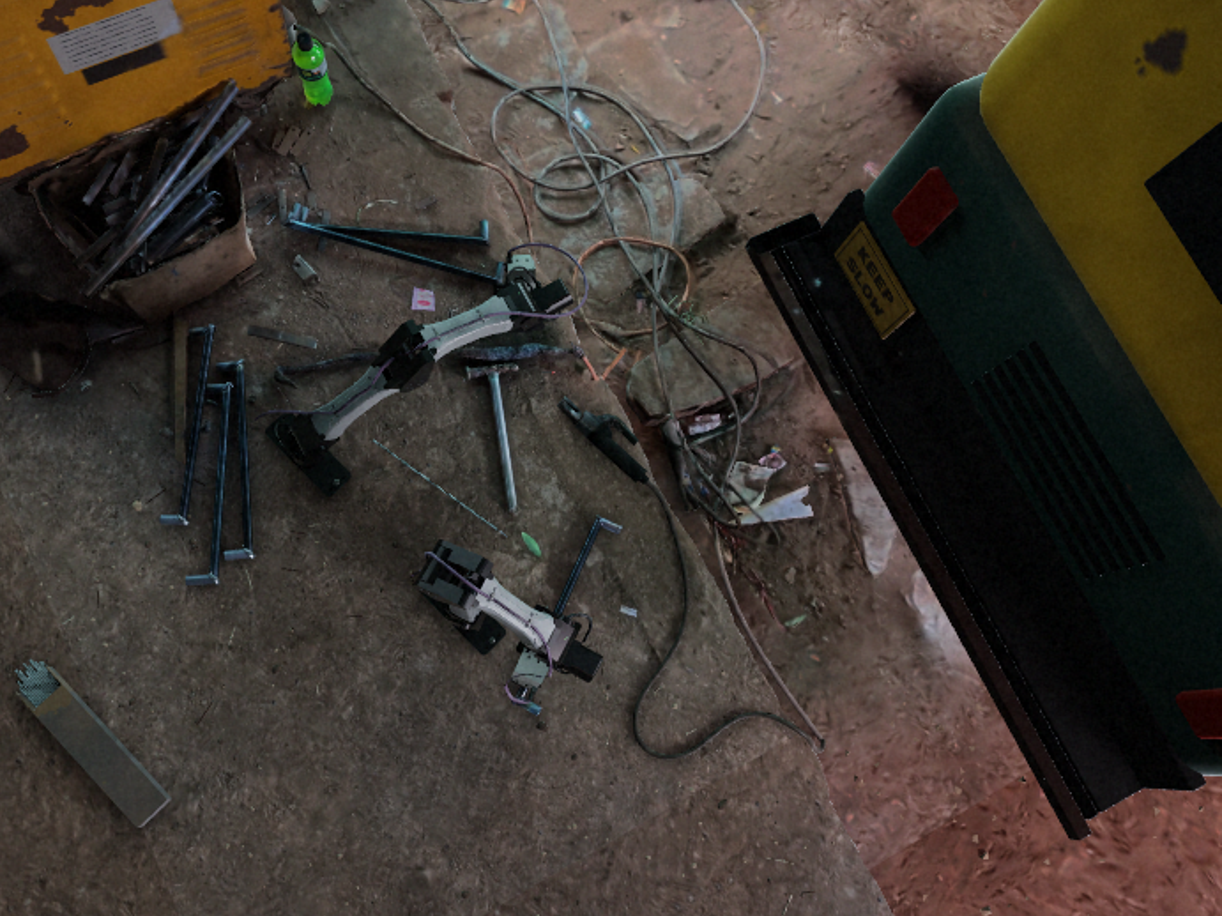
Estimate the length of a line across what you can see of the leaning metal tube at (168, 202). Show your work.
Actual span: about 50.3 cm
Edge pixels: (84, 295), (247, 118)
Span in the image = sqrt((247 - 84)^2 + (295 - 118)^2) = 241 px
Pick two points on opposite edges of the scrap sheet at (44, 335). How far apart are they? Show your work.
Actual span: about 18.9 cm
Edge pixels: (30, 382), (56, 298)
Span in the image = sqrt((56 - 30)^2 + (382 - 298)^2) = 88 px
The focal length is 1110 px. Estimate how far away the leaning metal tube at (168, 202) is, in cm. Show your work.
Depth = focal length * actual span / span in the image = 1110 * 50.3 / 241 = 231.7 cm
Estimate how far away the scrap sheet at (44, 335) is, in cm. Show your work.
Depth = focal length * actual span / span in the image = 1110 * 18.9 / 88 = 238.4 cm
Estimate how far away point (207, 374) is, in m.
2.324
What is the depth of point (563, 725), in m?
2.220
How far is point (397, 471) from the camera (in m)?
2.337
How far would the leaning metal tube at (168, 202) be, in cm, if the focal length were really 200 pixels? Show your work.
Depth = focal length * actual span / span in the image = 200 * 50.3 / 241 = 41.7 cm
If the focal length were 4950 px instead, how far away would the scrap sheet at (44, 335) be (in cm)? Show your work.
Depth = focal length * actual span / span in the image = 4950 * 18.9 / 88 = 1063.1 cm
